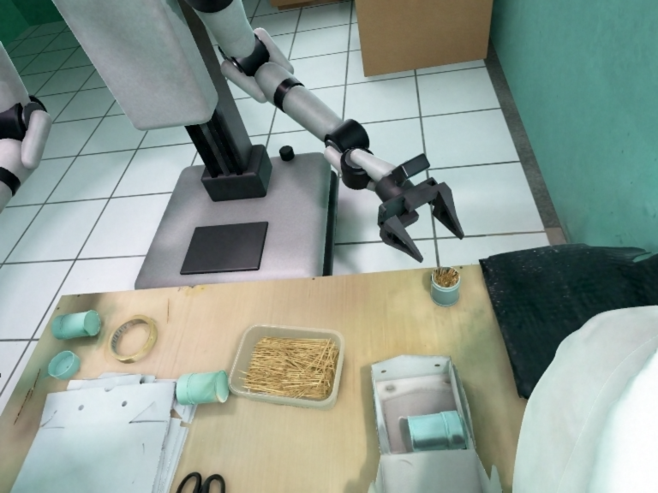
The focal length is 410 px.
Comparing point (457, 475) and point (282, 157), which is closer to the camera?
point (457, 475)

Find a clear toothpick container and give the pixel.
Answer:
[246, 347]

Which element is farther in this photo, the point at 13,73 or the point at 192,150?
the point at 192,150

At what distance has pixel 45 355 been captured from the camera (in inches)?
31.42

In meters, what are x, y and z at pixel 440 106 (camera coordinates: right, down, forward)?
(0.416, -0.521, 1.540)

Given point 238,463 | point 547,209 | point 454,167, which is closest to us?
point 238,463

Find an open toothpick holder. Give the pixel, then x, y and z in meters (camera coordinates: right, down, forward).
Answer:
(446, 297), at (0.196, 0.085, 0.687)

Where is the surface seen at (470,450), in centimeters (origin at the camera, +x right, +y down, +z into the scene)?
(17.4, 25.1, 50.8)

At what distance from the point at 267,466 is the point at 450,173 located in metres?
1.018

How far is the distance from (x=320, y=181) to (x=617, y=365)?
2.977ft

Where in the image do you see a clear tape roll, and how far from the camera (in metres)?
(142, 353), 0.745 metres

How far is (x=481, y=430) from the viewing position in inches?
22.82

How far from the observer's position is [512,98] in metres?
1.494

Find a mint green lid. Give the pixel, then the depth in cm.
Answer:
(56, 366), 77.1 cm

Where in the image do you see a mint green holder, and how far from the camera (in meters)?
(188, 394), 0.645 meters

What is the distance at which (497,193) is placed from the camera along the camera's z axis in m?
1.225

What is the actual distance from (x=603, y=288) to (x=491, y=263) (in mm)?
170

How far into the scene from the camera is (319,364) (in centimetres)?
64.3

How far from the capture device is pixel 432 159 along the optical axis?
1.367 m

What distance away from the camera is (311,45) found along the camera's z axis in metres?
2.042

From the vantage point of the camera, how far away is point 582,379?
1.011 feet

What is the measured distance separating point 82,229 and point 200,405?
108.4 centimetres
